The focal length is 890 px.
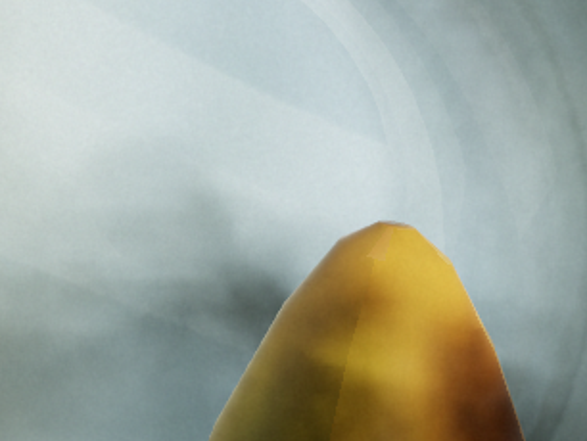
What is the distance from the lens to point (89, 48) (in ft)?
0.29

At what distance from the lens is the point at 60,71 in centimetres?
9.0

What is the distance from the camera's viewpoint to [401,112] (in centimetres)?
9.6

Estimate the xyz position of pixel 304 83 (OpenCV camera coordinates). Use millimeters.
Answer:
(1, -14, 93)

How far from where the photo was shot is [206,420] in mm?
112

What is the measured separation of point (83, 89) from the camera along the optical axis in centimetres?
9.1

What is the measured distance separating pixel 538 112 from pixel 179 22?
0.123 ft

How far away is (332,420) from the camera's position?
6.5cm

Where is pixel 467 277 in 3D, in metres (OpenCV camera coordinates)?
(0.021, 0.007, 0.104)

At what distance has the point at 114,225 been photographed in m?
0.10

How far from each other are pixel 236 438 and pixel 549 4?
47mm

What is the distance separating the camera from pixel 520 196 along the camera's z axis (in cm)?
9.7

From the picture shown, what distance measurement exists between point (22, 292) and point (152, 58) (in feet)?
0.10

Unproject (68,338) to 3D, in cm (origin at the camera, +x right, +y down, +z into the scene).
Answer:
(-2.6, 1.3, 10.5)

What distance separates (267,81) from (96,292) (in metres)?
0.03

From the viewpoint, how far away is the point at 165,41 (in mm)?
90
